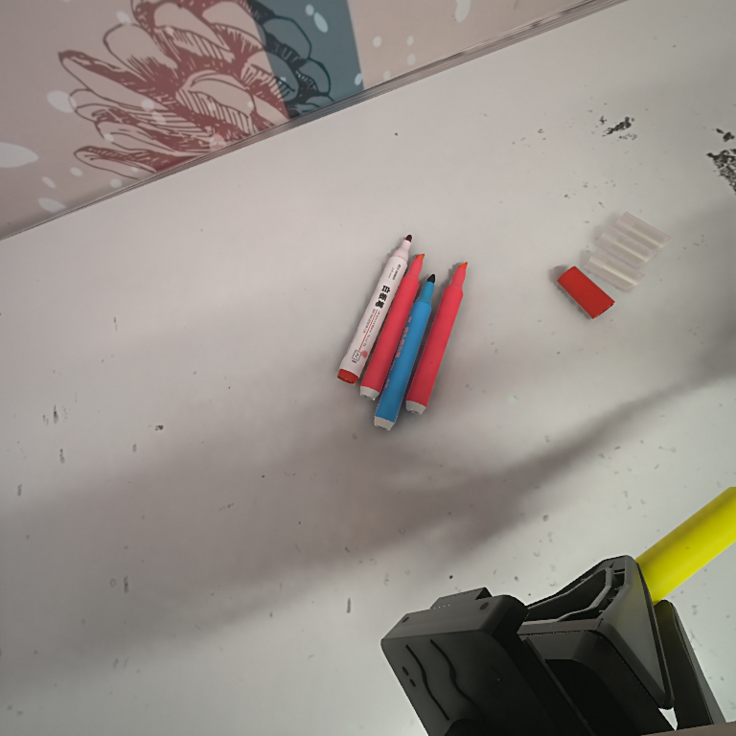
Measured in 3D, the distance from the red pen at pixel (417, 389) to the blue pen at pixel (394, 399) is 1.7 cm.
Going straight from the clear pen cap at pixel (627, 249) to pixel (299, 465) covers 28.4 cm.
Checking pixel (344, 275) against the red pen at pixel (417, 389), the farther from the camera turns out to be pixel (344, 275).
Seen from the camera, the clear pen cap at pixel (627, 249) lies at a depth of 25.3 cm.
